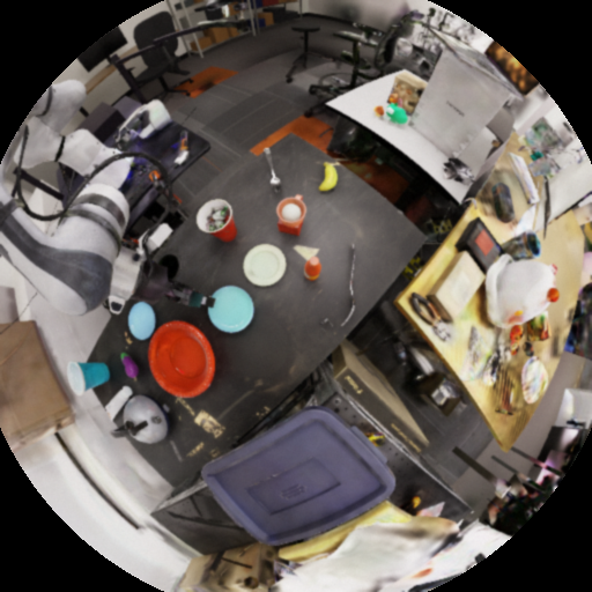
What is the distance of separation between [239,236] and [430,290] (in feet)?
1.539

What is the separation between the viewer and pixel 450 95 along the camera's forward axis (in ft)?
1.322

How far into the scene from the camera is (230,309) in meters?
0.470

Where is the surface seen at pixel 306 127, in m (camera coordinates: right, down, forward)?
(0.085, -1.303, 1.387)

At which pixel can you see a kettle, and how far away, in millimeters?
[146, 421], 396 millimeters

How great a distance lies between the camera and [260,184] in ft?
1.734

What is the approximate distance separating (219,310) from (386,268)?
0.394 metres

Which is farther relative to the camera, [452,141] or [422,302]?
[452,141]

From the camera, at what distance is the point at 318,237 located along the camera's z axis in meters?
0.507

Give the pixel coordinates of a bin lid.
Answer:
(282, 507)

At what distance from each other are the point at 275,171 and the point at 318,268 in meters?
0.317

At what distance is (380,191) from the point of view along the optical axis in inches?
51.41

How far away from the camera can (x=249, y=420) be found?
464 mm

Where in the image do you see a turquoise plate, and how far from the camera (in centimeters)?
[232, 301], 47.2 centimeters

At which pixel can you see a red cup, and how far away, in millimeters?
[214, 205], 435 millimeters

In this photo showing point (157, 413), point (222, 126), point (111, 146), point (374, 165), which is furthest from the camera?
point (222, 126)

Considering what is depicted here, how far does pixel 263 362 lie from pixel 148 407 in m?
0.327

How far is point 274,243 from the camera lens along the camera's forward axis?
508 millimetres

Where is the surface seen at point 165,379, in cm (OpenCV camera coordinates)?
(-30.8, 19.9, 44.1)

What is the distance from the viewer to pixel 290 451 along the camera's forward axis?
1.110ft

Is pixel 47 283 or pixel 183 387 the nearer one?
pixel 47 283

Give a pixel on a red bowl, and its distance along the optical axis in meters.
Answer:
(170,355), 0.481 meters

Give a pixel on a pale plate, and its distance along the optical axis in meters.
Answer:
(273, 266), 0.500 meters
